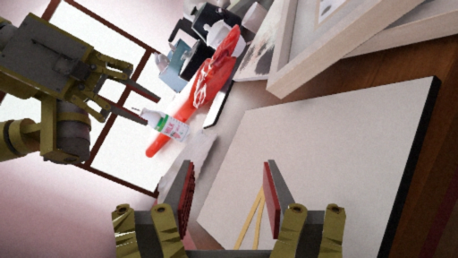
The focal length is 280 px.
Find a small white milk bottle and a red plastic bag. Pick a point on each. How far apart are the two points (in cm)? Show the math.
Small white milk bottle: pixel (159, 121), depth ≈ 74.4 cm
Red plastic bag: pixel (217, 78), depth ≈ 69.8 cm
Offset across the image ≈ 18.6 cm
Depth offset = 74.4 - 69.8 = 4.6 cm
Straight-line distance = sqrt(offset across the image^2 + depth offset^2) = sqrt(18.6^2 + 4.6^2) = 19.2 cm
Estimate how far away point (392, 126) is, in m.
0.21
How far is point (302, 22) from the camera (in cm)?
35.6
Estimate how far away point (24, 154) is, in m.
0.61
